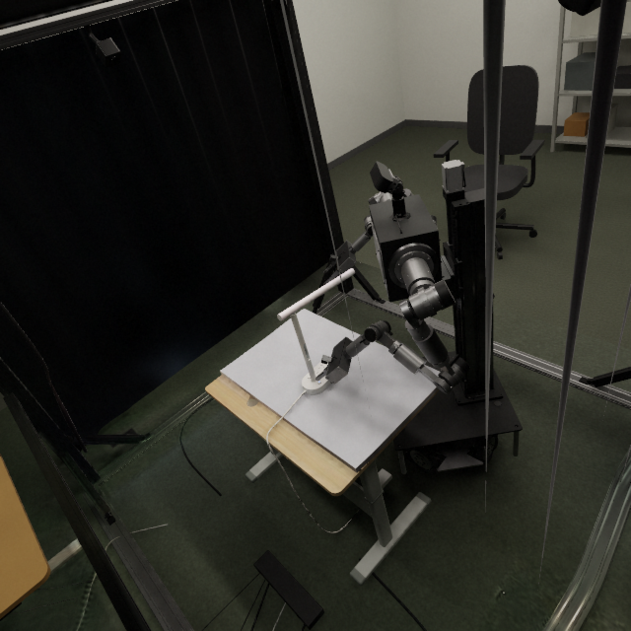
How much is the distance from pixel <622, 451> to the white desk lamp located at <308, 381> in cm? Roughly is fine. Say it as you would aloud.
one hundred thirty-nine centimetres
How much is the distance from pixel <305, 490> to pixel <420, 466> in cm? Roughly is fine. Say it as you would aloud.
fifty-four centimetres
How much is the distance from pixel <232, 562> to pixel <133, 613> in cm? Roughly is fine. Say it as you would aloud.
eighty-nine centimetres
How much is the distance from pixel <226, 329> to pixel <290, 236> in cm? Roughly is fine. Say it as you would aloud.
seventy-one centimetres
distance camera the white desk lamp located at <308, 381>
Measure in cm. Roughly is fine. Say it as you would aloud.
one hundred eighty centimetres
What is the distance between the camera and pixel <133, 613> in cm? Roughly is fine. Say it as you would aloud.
one hundred seventeen centimetres
